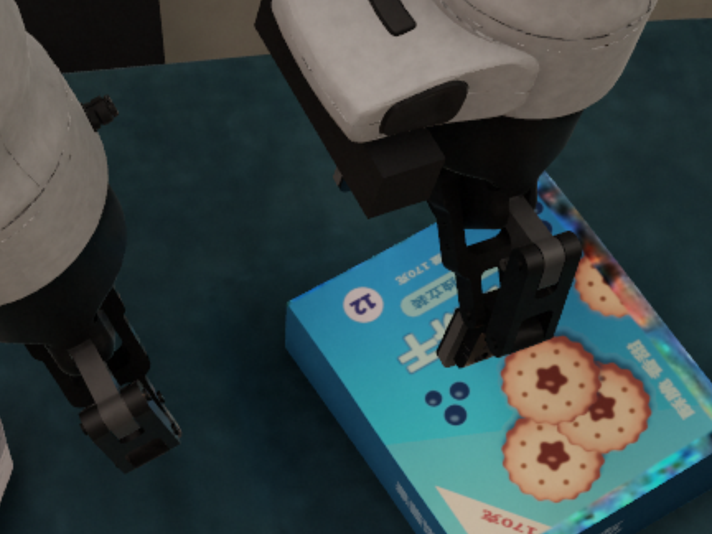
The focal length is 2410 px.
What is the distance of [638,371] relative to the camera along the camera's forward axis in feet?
3.466

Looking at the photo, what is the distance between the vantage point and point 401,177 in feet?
2.705

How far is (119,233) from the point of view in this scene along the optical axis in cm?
85.7

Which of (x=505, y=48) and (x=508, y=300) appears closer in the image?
(x=505, y=48)

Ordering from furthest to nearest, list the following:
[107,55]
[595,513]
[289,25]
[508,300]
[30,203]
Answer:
[107,55]
[595,513]
[508,300]
[289,25]
[30,203]

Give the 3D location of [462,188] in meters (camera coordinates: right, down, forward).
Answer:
(0.040, -0.030, 0.914)

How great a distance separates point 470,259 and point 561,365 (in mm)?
147

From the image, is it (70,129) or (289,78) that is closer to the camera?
(70,129)

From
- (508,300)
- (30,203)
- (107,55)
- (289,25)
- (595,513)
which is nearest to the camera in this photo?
(30,203)

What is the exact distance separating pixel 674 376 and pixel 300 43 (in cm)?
30.9

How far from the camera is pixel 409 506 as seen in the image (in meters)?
1.053

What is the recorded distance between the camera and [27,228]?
2.562 ft

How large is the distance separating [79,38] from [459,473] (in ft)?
1.440

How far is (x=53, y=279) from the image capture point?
0.813m

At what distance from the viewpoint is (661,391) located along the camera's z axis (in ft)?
3.451

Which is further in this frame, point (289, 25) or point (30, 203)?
point (289, 25)

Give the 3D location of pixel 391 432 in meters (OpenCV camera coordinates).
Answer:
(0.015, 0.072, 1.041)

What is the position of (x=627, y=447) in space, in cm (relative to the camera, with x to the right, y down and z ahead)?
(11.7, 7.8, 103.9)

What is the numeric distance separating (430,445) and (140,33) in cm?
41.5

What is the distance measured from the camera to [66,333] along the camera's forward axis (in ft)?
2.816

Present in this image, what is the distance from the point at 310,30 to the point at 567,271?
149 millimetres

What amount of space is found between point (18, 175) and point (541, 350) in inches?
14.09

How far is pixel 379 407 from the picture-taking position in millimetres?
1046
